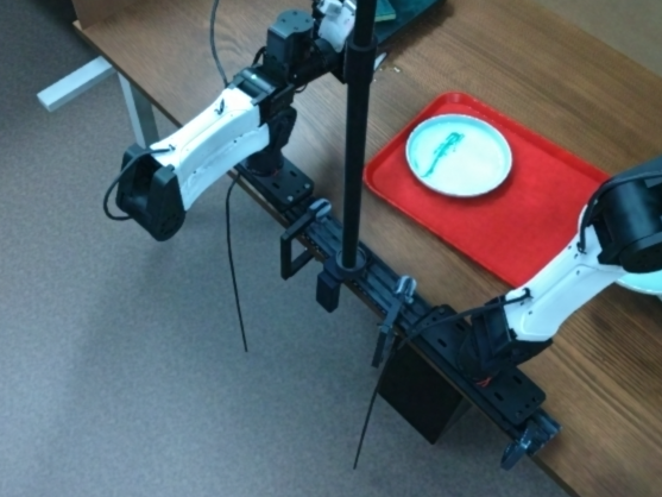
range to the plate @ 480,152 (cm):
132
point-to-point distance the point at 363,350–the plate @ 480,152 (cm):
77
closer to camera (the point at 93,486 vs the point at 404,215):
point at 404,215
